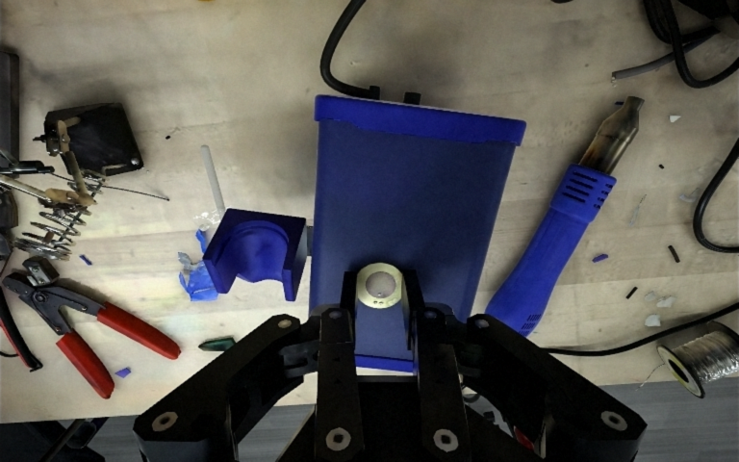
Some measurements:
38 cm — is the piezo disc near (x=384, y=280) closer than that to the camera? yep
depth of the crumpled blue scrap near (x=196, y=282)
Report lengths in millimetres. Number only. 333
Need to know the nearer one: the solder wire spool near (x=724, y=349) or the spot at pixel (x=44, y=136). spot at pixel (x=44, y=136)
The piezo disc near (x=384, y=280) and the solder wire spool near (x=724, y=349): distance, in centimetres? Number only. 36.6
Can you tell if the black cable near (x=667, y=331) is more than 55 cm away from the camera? nope
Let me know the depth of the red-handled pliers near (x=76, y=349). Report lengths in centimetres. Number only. 36.2
